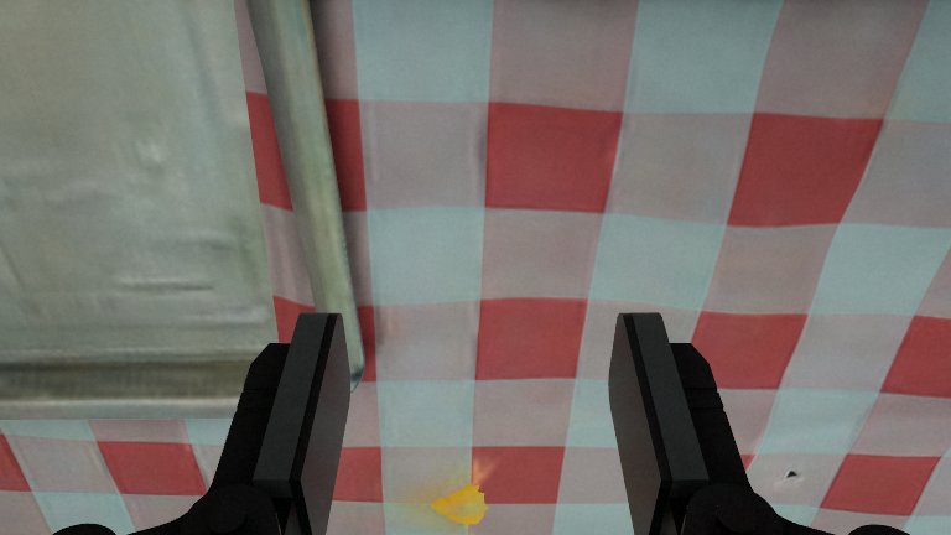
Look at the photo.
Can you see if the point at column 853, row 421 is left of the fingertips?
Answer: No
Which side would I find the point at column 921, row 356 on relative to my fingers, left or right?
Answer: Right
Is the point at column 853, row 421 beyond where the jaws end up after a 30 centimeters advance along their pointing direction?
Answer: No
How far do the fingertips need to slide left or right to match up with the point at column 128, row 337?
Answer: Left: 13.3 centimeters
How far in the gripper's pointing direction does the point at column 921, row 356 lie beyond the fingertips?
Answer: Around 11.8 centimeters
How far forward of the tool tip is the point at column 128, row 337, along the tool axis?
Answer: Around 12.3 centimeters
